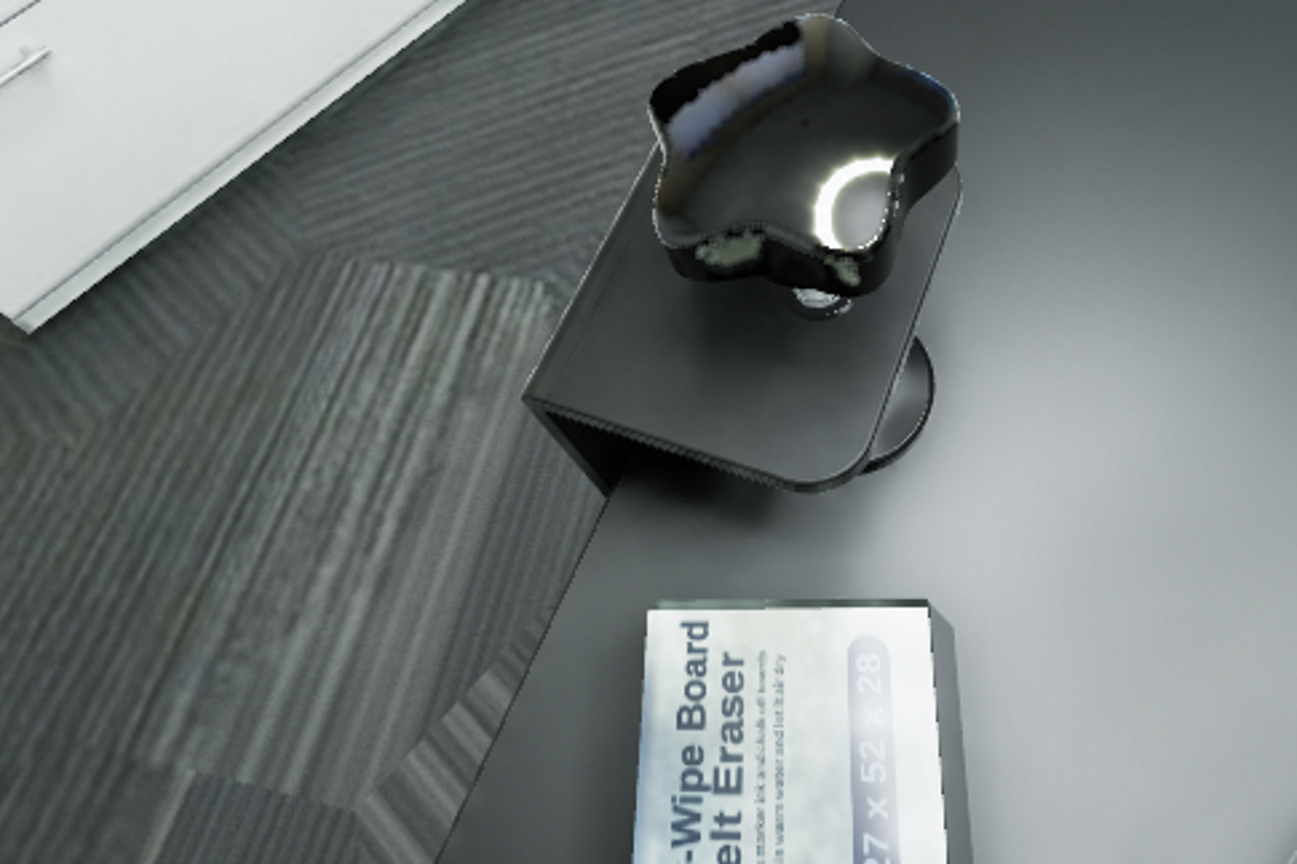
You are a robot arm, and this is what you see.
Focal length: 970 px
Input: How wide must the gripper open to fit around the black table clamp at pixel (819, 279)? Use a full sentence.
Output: The physical width of the black table clamp at pixel (819, 279) comes out to 7.5 cm.
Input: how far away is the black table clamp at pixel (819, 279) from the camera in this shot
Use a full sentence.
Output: The black table clamp at pixel (819, 279) is at a depth of 13.8 cm.
